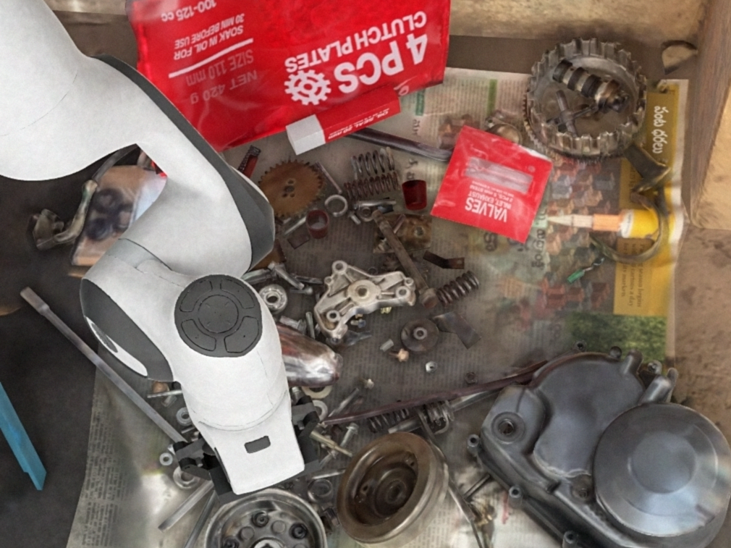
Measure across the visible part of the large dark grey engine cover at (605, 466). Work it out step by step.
True size ≈ 16.8 cm
Edges: (540, 519), (681, 405)
Apparent size = √((681 - 540)² + (519 - 405)²) = 181 px
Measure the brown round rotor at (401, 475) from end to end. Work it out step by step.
True size ≈ 11.2 cm
Edges: (357, 542), (426, 439)
Apparent size = √((426 - 357)² + (542 - 439)²) = 124 px
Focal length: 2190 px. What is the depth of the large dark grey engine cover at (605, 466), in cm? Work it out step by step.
Distance from the camera = focal length · true size / apparent size = 2190 · 16.8 / 181 = 203.3 cm
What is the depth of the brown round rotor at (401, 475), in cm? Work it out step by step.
Distance from the camera = focal length · true size / apparent size = 2190 · 11.2 / 124 = 197.8 cm
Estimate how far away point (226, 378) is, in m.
1.739
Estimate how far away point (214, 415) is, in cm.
181.5
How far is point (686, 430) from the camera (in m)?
1.991
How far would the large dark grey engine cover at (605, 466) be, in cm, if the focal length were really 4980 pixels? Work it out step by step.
Distance from the camera = focal length · true size / apparent size = 4980 · 16.8 / 181 = 462.2 cm
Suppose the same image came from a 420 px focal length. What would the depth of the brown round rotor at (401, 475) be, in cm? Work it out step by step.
Distance from the camera = focal length · true size / apparent size = 420 · 11.2 / 124 = 37.9 cm
